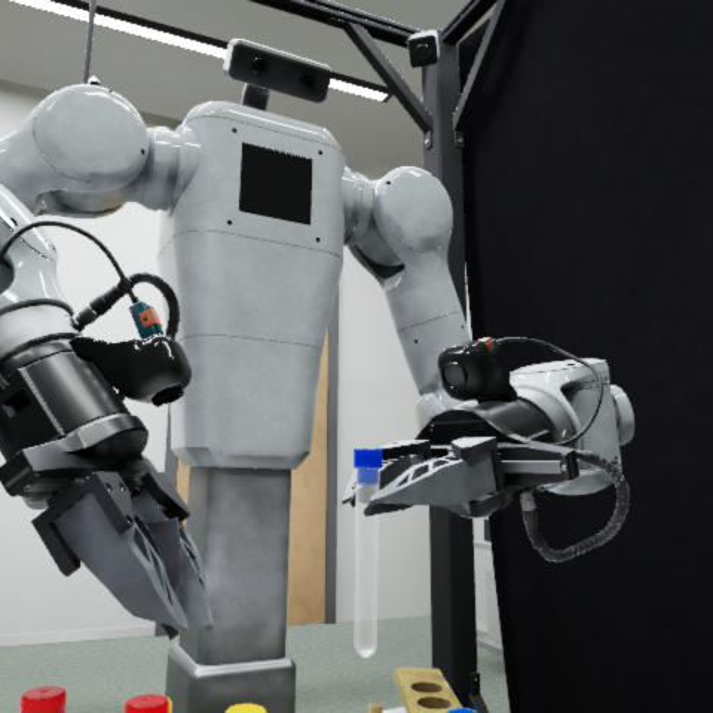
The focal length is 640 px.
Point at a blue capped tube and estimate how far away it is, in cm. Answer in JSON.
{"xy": [367, 476], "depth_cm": 35.0}
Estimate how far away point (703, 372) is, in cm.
117.9
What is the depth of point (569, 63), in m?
1.488
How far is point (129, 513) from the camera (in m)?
0.309
